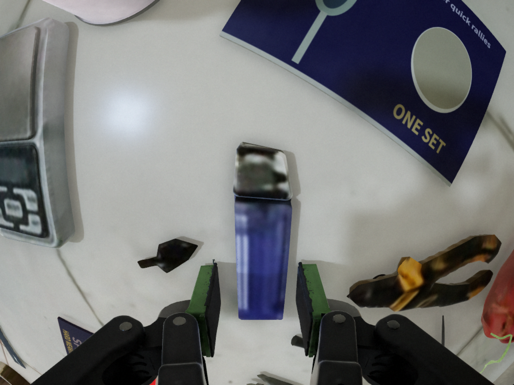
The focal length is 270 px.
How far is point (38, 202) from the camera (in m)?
0.099
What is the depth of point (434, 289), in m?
0.120
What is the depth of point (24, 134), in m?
0.089
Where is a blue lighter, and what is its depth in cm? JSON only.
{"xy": [258, 195], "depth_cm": 10.5}
